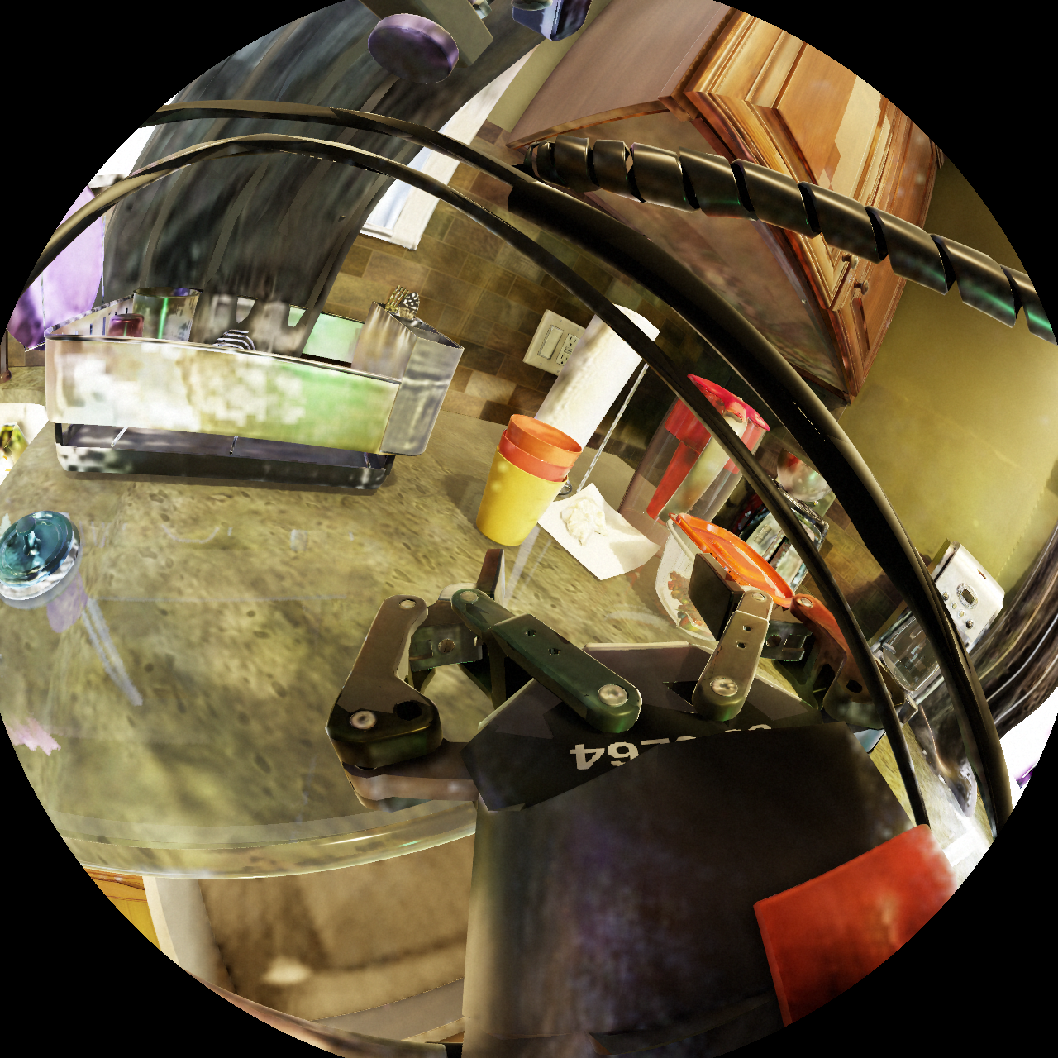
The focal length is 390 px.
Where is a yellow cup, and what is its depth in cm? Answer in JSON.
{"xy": [505, 487], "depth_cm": 35.6}
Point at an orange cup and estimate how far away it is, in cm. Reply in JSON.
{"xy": [540, 434], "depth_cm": 39.9}
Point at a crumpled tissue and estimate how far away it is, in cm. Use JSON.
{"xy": [580, 511], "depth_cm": 50.1}
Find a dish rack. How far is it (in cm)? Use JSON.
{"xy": [245, 434], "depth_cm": 24.0}
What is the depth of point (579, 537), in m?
0.474
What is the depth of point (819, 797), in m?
0.027
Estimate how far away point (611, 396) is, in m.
0.506
